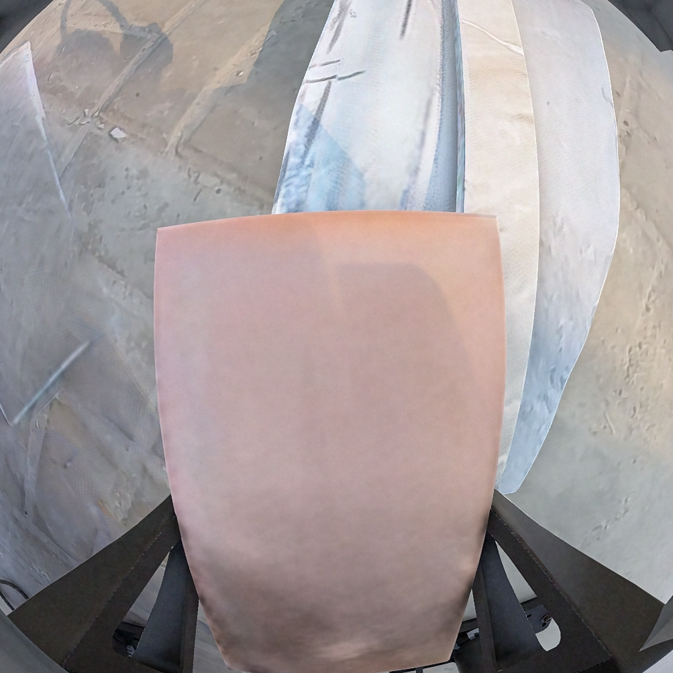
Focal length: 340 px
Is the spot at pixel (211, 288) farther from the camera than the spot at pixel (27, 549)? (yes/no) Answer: no
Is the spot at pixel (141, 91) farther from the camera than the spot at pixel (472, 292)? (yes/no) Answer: yes
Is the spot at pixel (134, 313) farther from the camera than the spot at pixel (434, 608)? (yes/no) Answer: yes
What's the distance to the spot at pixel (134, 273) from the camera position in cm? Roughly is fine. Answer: about 22 centimeters
